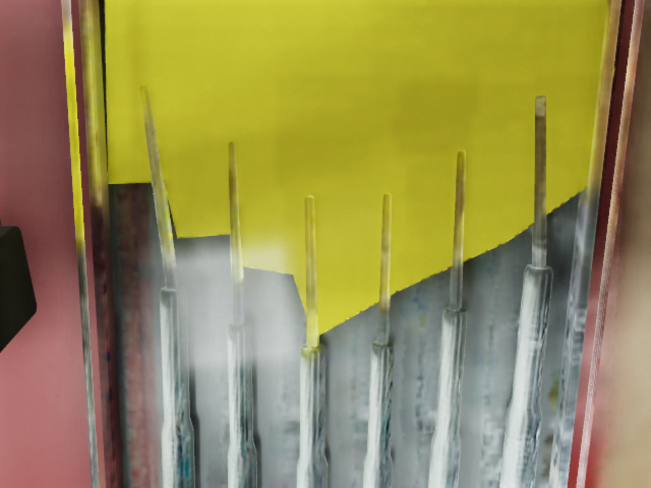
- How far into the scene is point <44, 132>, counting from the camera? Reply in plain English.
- Close to 10.2 cm.
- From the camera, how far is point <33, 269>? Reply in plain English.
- That's 10.6 cm.
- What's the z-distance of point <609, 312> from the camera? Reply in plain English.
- It's about 10.6 cm away.
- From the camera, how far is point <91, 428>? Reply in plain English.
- 9.1 cm from the camera.
